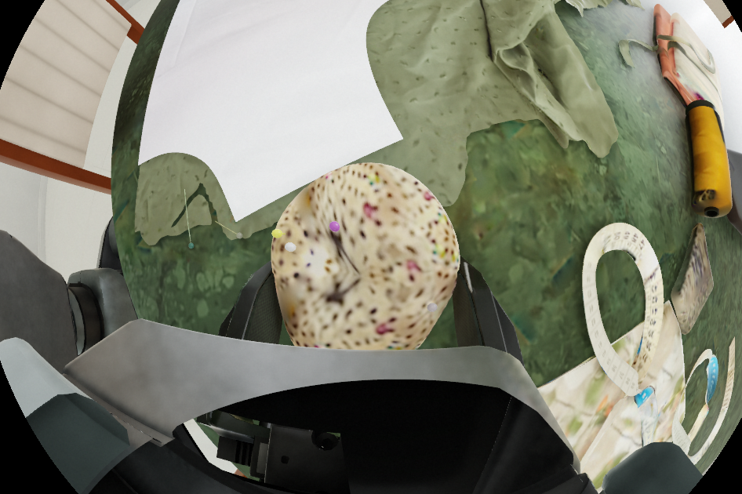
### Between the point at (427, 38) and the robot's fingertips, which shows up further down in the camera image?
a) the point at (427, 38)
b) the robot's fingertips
b) the robot's fingertips

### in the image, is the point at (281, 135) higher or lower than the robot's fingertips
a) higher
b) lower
a) higher

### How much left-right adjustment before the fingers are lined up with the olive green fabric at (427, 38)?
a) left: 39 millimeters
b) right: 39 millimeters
b) right: 39 millimeters

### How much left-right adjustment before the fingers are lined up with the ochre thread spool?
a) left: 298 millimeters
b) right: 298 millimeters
b) right: 298 millimeters

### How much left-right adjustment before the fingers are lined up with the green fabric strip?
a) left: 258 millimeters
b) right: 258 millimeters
b) right: 258 millimeters

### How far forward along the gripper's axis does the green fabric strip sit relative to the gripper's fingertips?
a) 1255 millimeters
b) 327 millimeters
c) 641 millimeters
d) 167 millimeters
d) 167 millimeters

